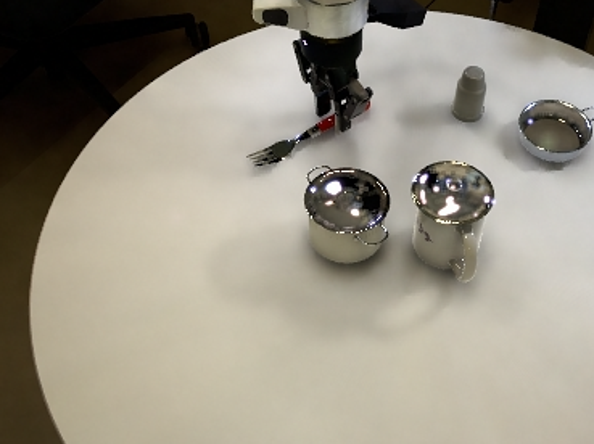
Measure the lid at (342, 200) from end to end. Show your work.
Physical span ≈ 9.7 cm
Opposite edges: (304, 200), (389, 200)
Apparent span = 389 - 304 = 85 px
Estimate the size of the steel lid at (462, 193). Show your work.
Physical span ≈ 9.4 cm
Opposite edges: (412, 193), (494, 193)
Apparent span = 494 - 412 = 82 px
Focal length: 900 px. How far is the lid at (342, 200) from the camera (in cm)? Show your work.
Depth = focal length × physical span / apparent span = 900 × 9.7 / 85 = 102.7 cm
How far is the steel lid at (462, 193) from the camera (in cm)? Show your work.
Depth = focal length × physical span / apparent span = 900 × 9.4 / 82 = 103.2 cm
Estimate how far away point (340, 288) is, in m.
1.05
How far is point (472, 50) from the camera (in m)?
1.31
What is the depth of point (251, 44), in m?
1.28
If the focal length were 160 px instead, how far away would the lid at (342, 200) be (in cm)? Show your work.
Depth = focal length × physical span / apparent span = 160 × 9.7 / 85 = 18.3 cm
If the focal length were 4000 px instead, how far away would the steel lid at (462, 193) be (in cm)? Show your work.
Depth = focal length × physical span / apparent span = 4000 × 9.4 / 82 = 458.5 cm
